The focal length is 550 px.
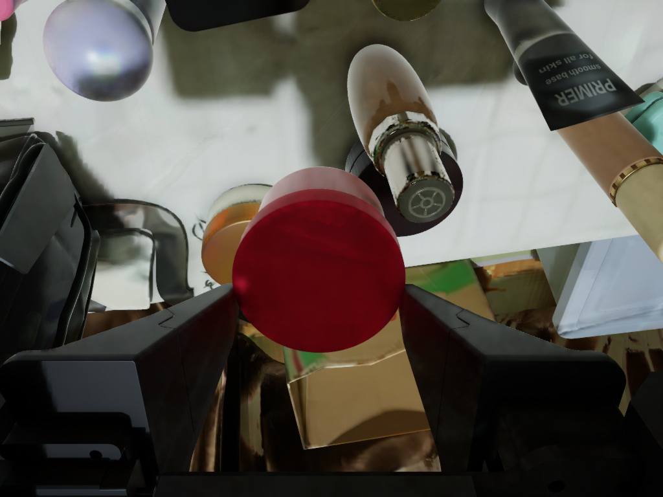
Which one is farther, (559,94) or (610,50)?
(610,50)

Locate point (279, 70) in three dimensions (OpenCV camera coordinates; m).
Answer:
(-0.031, -0.104, 0.321)

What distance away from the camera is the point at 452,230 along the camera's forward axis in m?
0.42

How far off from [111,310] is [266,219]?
2.555 ft

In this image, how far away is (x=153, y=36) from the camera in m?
0.22

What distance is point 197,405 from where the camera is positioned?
0.469 feet

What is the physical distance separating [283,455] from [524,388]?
1.07m

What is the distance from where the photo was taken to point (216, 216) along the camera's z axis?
35.7 cm

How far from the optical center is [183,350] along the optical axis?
0.13 metres

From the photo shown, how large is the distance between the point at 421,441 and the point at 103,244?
867mm

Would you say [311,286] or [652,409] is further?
[311,286]

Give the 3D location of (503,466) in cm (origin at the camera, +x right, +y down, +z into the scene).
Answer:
(3.4, 4.4, 10.9)

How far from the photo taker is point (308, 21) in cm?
30.3

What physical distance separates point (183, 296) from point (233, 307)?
275mm

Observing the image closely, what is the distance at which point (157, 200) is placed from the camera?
37.4 cm

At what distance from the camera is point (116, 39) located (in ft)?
0.63

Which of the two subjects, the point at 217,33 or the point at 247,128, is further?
the point at 247,128
